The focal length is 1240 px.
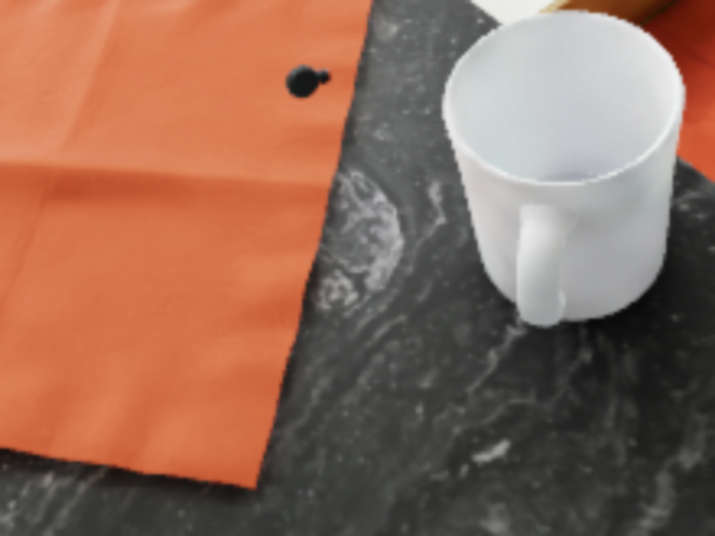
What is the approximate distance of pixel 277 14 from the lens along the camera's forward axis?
54.4 cm

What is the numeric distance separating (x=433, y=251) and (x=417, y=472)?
0.285ft

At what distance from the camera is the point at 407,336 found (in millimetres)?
448

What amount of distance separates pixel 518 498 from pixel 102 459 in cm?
14.3

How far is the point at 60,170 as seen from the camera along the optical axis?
508mm

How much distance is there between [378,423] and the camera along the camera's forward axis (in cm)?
43.2

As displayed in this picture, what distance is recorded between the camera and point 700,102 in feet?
2.16

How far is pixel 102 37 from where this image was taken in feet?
1.82

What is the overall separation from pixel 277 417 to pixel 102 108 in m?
0.17

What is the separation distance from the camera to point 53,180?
1.666 ft

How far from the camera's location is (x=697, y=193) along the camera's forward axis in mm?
461

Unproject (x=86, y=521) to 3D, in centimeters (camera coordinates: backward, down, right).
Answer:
(-43.0, 8.7, -9.4)

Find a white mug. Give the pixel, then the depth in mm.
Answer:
[547, 229], 371 mm

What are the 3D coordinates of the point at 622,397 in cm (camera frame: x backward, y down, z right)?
(-42.3, 4.2, 8.6)
